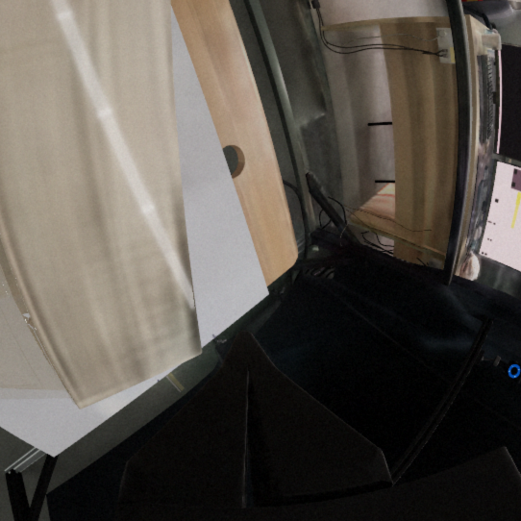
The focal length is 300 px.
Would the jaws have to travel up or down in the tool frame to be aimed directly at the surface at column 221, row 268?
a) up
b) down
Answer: b) down
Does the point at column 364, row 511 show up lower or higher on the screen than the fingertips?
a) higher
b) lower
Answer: b) lower
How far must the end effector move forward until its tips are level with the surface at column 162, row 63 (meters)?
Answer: 0.014 meters.
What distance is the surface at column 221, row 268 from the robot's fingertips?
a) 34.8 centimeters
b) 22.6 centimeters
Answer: a) 34.8 centimeters
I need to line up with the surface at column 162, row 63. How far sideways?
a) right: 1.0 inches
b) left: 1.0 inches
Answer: b) left: 1.0 inches
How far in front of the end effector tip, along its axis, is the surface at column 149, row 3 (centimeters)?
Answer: 1.1 centimeters.
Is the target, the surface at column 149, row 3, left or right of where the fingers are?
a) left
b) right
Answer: a) left
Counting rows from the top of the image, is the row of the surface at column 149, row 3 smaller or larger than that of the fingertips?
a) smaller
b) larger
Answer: a) smaller
